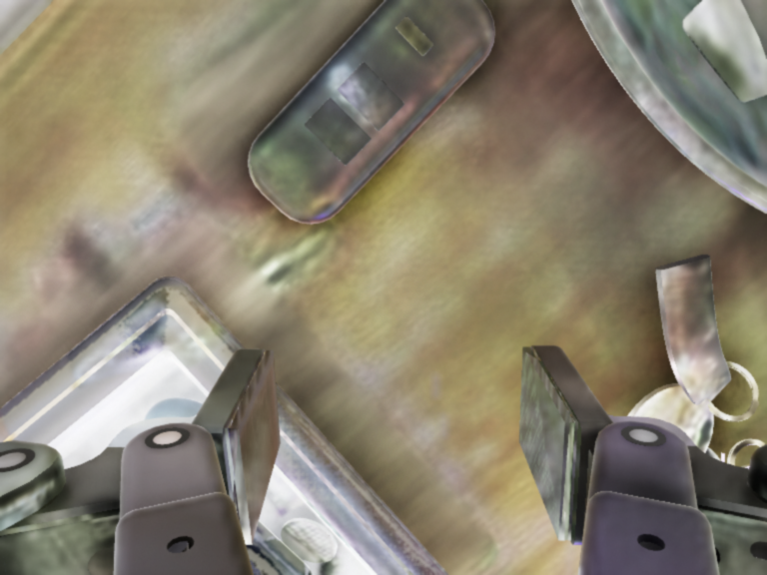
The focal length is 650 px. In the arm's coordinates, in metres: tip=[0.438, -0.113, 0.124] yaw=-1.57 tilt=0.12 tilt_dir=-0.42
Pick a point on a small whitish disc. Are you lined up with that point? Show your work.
Small whitish disc: at (297, 530)
Going straight down, the gripper lands at: (379, 300)
Gap right in the picture: about -0.029 m
Gap up in the picture: about -0.081 m
Picture right, in the arm's axes = (cos(yaw), sin(yaw)) = (cos(-1.57), sin(-1.57)) = (0.001, -1.000)
Picture up, in the arm's axes = (-sin(yaw), cos(yaw)) = (1.000, 0.001)
Move = gap right * picture right + gap up * picture up = -0.029 * (0.001, -1.000) + (-0.081) * (1.000, 0.001) = (-0.081, 0.029) m
Target = tip + move = (0.438, -0.113) + (-0.081, 0.029) = (0.357, -0.084) m
Distance to move = sqrt((-0.081)^2 + 0.029^2) = 0.086 m
Lined up (within 0.02 m)? 0.086 >= 0.02, so no
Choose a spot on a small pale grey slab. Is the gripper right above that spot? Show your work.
Small pale grey slab: at (720, 20)
Going straight down, the gripper lands at: (379, 300)
Gap right in the picture: about 0.107 m
Gap up in the picture: about 0.092 m
Picture right, in the arm's axes = (cos(yaw), sin(yaw)) = (cos(-1.57), sin(-1.57)) = (0.001, -1.000)
Picture up, in the arm's axes = (-sin(yaw), cos(yaw)) = (1.000, 0.001)
Move = gap right * picture right + gap up * picture up = 0.107 * (0.001, -1.000) + 0.092 * (1.000, 0.001) = (0.092, -0.107) m
Target = tip + move = (0.438, -0.113) + (0.092, -0.107) = (0.530, -0.220) m
Distance to move = sqrt(0.092^2 + (-0.107)^2) = 0.141 m
Lined up (within 0.02 m)? 0.141 >= 0.02, so no
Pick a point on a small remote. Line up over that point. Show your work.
Small remote: at (388, 71)
Going straight down, the gripper lands at: (379, 300)
Gap right in the picture: about 0.003 m
Gap up in the picture: about 0.076 m
Picture right, in the arm's axes = (cos(yaw), sin(yaw)) = (cos(-1.57), sin(-1.57)) = (0.001, -1.000)
Picture up, in the arm's axes = (-sin(yaw), cos(yaw)) = (1.000, 0.001)
Move = gap right * picture right + gap up * picture up = 0.003 * (0.001, -1.000) + 0.076 * (1.000, 0.001) = (0.076, -0.003) m
Target = tip + move = (0.438, -0.113) + (0.076, -0.003) = (0.514, -0.116) m
Distance to move = sqrt(0.076^2 + (-0.003)^2) = 0.076 m
Lined up already (within 0.02 m)? 0.076 >= 0.02, so no
